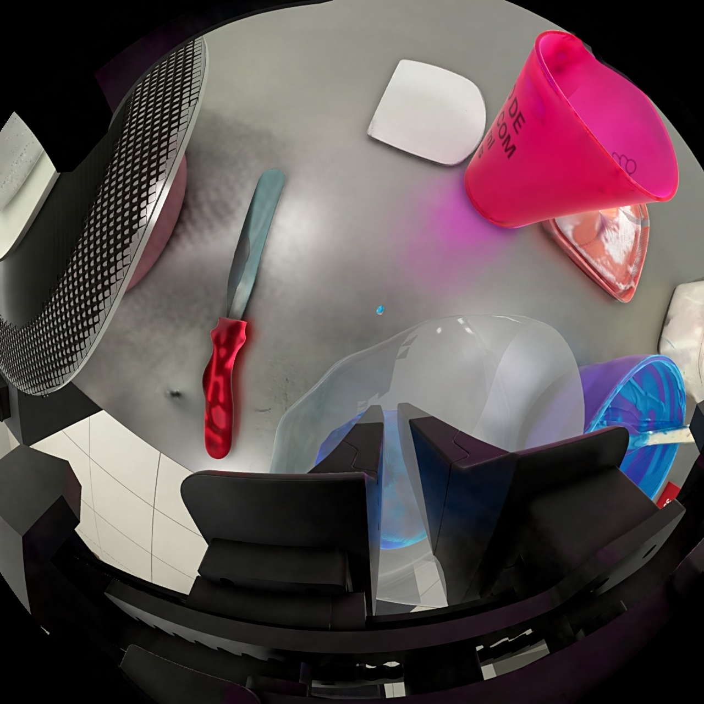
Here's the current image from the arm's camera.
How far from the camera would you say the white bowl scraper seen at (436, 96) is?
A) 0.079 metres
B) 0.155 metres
B
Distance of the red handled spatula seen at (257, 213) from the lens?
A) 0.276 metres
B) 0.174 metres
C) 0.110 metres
B
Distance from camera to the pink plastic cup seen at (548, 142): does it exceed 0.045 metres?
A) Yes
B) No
A
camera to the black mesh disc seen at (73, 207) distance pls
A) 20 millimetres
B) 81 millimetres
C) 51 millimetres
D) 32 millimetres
B
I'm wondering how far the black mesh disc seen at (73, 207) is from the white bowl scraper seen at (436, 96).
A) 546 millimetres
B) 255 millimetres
B
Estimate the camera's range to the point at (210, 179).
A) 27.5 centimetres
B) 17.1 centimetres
B
